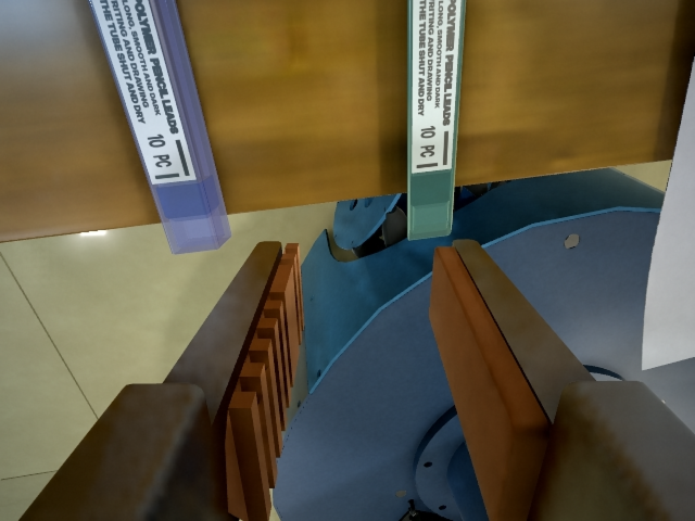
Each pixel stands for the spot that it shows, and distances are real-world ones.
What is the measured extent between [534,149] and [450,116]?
2.3 centimetres

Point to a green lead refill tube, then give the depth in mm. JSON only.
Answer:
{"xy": [439, 65], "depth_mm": 67}

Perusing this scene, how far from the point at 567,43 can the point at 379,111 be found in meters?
0.035

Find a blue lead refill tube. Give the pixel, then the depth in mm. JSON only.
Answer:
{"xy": [193, 193], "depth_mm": 73}

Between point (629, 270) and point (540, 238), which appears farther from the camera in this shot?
point (629, 270)

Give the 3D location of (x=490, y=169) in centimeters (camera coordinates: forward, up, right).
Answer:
(8.4, 1.8, 2.8)

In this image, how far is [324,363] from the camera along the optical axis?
0.359 meters

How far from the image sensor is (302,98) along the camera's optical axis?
0.237 feet

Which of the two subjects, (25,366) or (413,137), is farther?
(25,366)

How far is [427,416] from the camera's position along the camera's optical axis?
0.400 meters

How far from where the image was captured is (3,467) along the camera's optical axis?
73.8cm

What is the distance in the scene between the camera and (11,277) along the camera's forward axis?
559mm

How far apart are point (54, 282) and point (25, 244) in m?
0.062

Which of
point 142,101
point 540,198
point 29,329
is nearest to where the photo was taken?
point 142,101

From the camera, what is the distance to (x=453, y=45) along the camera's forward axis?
2.59 inches

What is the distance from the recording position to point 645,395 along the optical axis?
0.031 m

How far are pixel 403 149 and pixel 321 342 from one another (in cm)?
31.9

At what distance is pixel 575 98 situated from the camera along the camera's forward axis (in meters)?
0.078

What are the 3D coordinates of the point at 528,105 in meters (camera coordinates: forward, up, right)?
(0.078, 0.029, 0.034)
